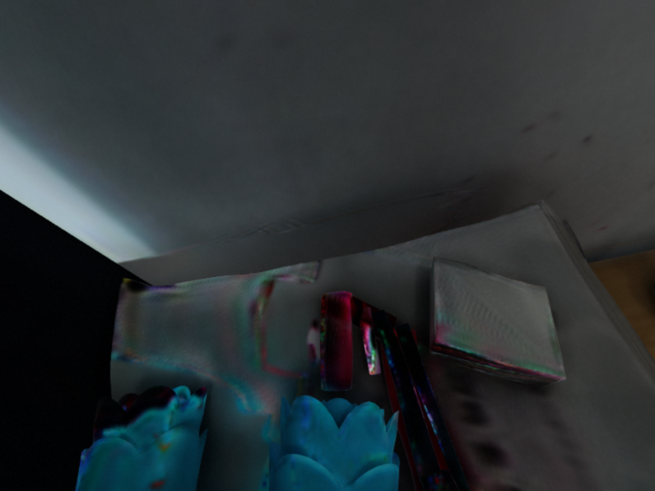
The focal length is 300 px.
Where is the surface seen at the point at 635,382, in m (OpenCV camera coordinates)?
(0.153, 0.069, 0.126)

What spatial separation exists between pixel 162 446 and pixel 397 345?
11.4 cm

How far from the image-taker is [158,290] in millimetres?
206

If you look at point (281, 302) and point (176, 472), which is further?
point (281, 302)

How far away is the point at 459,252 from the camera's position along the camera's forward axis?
0.576 ft

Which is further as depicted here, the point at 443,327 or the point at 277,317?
the point at 277,317

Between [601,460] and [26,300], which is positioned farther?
[26,300]

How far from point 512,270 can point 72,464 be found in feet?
0.84

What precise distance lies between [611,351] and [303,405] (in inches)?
6.27

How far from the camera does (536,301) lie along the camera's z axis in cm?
13.5

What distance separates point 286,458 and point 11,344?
0.16 m

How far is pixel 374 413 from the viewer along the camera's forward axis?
10.0 cm

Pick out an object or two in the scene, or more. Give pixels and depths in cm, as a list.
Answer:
- paper rose (327,484): 8.8 cm

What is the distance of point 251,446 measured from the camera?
14.9cm

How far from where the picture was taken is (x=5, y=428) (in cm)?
13.4

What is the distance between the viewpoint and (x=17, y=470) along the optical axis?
131 mm

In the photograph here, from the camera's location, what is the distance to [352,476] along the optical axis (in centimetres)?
9.1

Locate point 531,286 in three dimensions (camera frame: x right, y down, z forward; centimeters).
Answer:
(10.6, 2.3, 14.0)
